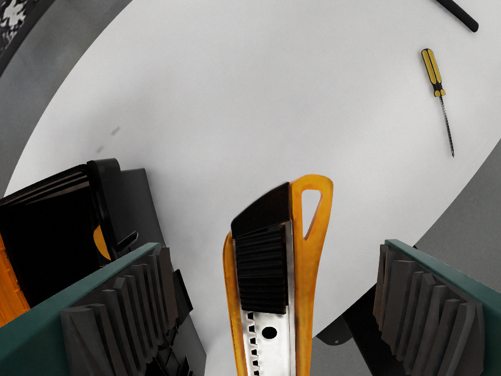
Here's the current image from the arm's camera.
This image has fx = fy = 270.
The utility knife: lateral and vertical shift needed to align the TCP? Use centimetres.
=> left by 0.3cm, down by 3.0cm
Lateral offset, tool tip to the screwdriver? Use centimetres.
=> right by 24.4cm
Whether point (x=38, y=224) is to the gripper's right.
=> no
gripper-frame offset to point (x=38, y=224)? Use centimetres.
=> left by 31.3cm, down by 2.1cm, forward by 19.1cm
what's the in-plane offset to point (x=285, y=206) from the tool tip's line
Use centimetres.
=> right by 0.4cm, up by 2.1cm
